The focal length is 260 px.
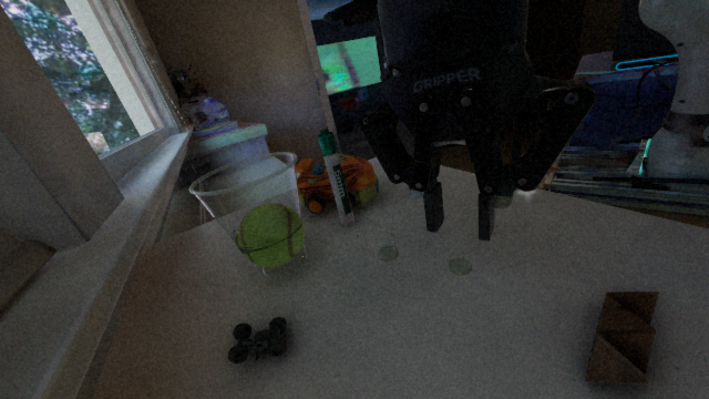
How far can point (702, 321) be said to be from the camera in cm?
15.2

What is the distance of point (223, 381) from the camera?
0.179 meters

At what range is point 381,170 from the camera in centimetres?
48.2

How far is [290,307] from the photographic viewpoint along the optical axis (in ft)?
0.745

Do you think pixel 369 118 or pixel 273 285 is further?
pixel 273 285

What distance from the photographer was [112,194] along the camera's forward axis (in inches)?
13.94

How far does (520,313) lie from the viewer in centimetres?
18.0

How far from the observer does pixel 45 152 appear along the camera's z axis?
0.256m

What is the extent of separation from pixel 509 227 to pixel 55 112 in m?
0.519

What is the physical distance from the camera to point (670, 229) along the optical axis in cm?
21.8

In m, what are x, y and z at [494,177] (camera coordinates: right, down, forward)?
(0.087, -0.013, 0.162)

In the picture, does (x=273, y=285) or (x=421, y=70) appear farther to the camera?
(x=273, y=285)

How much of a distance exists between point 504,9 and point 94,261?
33.3cm

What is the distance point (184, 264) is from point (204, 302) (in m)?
0.098

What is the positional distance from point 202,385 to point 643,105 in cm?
108.3

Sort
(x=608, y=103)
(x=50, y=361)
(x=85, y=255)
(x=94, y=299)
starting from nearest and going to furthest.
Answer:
1. (x=50, y=361)
2. (x=94, y=299)
3. (x=85, y=255)
4. (x=608, y=103)

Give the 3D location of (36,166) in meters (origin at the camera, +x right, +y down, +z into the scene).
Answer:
(-0.286, -0.029, 0.235)

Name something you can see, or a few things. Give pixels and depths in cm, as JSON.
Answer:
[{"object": "small black toy", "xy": [240, 331], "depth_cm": 19.1}, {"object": "green ball", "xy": [261, 256], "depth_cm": 23.9}, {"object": "green marker", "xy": [337, 185], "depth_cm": 30.3}, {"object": "clear plastic cup", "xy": [256, 210], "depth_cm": 21.3}]
